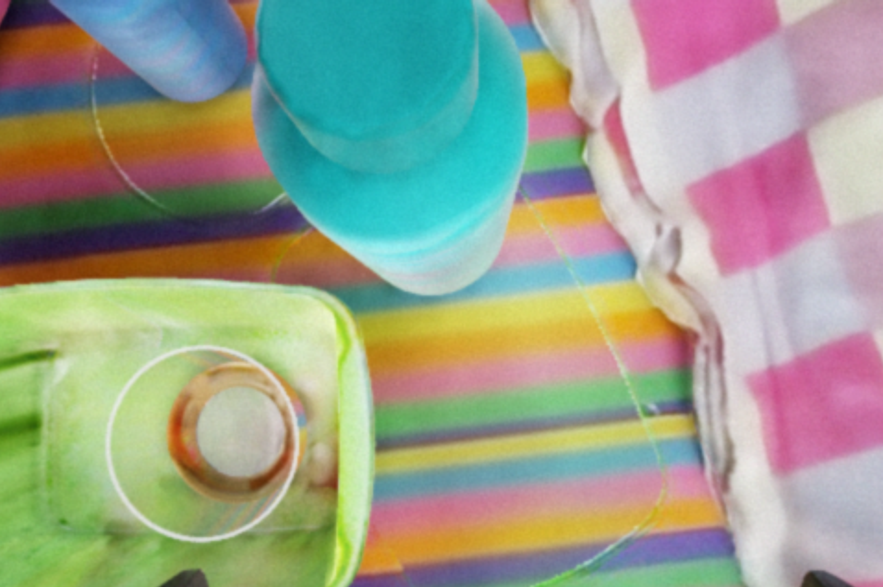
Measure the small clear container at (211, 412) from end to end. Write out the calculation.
Actual size ≈ 11.0 cm
Edge pixels: (158, 531), (246, 356)
Apparent size = sqrt((246 - 158)^2 + (531 - 356)^2) = 196 px
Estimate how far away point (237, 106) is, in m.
0.407
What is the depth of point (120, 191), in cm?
40.6
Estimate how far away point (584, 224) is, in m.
0.399
